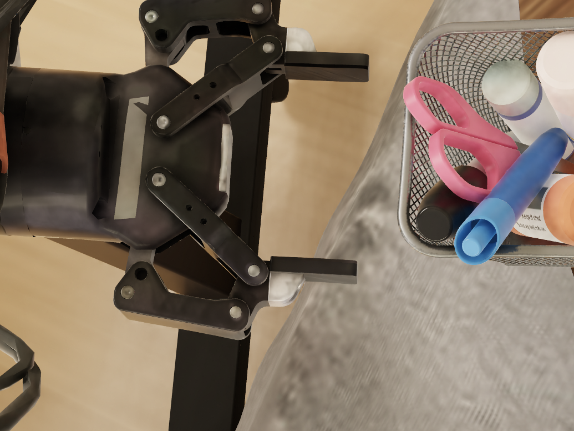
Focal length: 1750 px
Depth reading at the mesh pen bin @ x=466, y=27?
=> 720 mm
What's the range from the camera to the spot at pixel x=460, y=96?
=> 736 mm
Compare the depth of the spot at pixel x=382, y=132 and the blue marker @ x=478, y=228; which is closer to the camera?
=> The blue marker @ x=478, y=228
ok so the spot at pixel x=223, y=284 and the spot at pixel x=537, y=305, which one is further away from the camera in this shot
=> The spot at pixel x=223, y=284
Which is the more distant of the spot at pixel x=521, y=219 and the spot at pixel x=218, y=363?
=> The spot at pixel x=218, y=363
